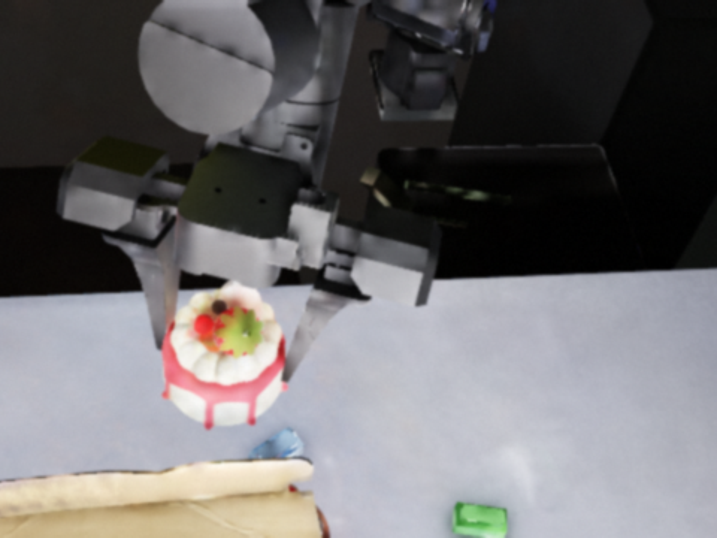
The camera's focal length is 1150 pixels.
The distance from the camera to the green toy brick at <496, 519> is 693 mm.
Between point <619, 209> and point <223, 171>, the one lying at greater depth is point <619, 209>.
Given point <519, 151> and the strawberry cake at <203, 369>, the farther one from the lens is point <519, 151>.
